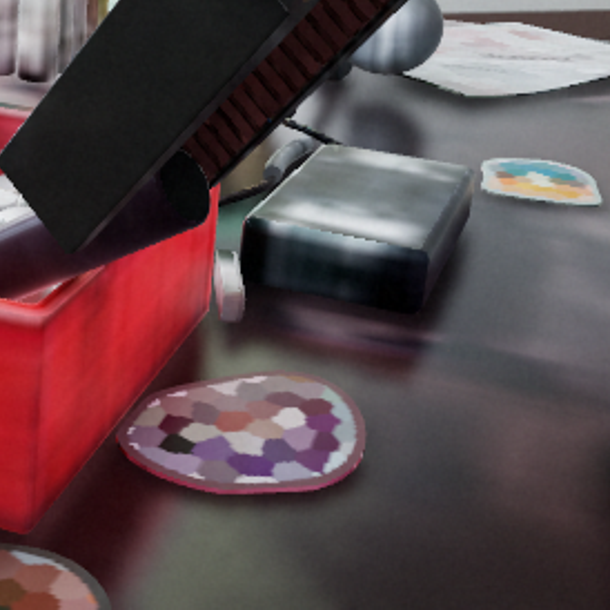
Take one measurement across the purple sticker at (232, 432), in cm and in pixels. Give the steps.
Actual size ≈ 6.4 cm
Edge pixels: (116, 438), (364, 427)
Size in the image = √((364 - 116)² + (438 - 427)²) = 248 px
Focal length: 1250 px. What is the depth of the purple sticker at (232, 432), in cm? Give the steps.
Distance from the camera = focal length · actual size / size in the image = 1250 · 6.4 / 248 = 32.3 cm
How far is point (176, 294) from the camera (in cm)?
34.8
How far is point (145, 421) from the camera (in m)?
0.32
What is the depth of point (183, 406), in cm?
32.5
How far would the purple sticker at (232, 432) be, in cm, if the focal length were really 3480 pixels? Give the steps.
Distance from the camera = focal length · actual size / size in the image = 3480 · 6.4 / 248 = 89.8 cm
